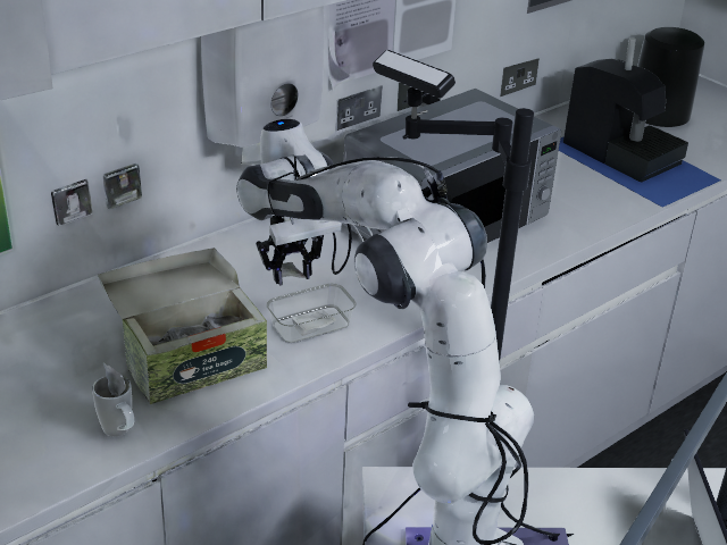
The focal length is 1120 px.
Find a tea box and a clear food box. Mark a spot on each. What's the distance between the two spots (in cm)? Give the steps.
Tea box: at (150, 300), depth ≈ 224.9 cm
Clear food box: at (317, 298), depth ≈ 243.6 cm
Offset across the image ≈ 32.6 cm
Depth offset = 243.6 − 224.9 = 18.7 cm
Total distance = √(offset across the image² + depth offset²) = √(32.6² + 18.7²) = 37.6 cm
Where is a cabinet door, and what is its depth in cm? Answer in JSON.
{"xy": [587, 387], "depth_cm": 306.1}
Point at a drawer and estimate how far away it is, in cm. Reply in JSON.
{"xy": [610, 275], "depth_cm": 284.9}
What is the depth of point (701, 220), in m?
3.030
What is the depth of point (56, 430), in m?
2.100
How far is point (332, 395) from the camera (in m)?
2.321
